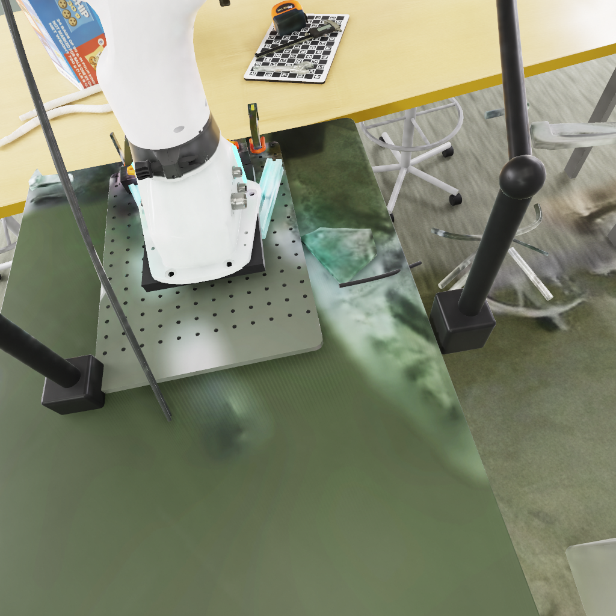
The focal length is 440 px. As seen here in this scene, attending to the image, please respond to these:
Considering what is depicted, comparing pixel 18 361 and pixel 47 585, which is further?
pixel 18 361

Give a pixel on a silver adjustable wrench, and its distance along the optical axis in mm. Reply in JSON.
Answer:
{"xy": [295, 68], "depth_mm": 1051}

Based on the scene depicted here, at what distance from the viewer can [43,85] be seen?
1159 mm

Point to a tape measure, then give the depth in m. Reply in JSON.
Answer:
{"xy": [283, 15], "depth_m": 1.121}

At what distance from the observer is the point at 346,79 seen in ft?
3.39

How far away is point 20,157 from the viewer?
101.2 centimetres

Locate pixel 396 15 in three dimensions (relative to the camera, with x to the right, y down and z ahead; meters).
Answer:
(0.233, -0.768, 1.152)

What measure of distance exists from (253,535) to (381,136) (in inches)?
89.08

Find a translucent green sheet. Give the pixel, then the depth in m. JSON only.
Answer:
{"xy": [353, 246], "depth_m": 0.659}

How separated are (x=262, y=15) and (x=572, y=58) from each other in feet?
2.63

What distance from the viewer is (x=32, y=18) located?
1.02m

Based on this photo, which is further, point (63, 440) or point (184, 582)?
point (63, 440)

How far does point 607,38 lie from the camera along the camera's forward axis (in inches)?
39.68

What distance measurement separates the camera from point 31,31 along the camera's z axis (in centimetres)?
132.2

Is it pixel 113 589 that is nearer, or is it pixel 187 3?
pixel 187 3

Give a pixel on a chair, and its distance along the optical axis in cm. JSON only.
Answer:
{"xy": [404, 156], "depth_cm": 209.3}

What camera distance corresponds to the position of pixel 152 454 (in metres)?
0.53

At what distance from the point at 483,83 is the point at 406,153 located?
1.11 m

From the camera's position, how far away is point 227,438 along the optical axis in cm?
53.5

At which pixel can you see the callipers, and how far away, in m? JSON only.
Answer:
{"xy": [321, 32], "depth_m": 1.113}

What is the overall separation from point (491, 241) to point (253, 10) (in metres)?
1.18

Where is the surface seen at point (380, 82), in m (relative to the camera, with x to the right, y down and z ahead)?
(0.167, -0.519, 1.012)
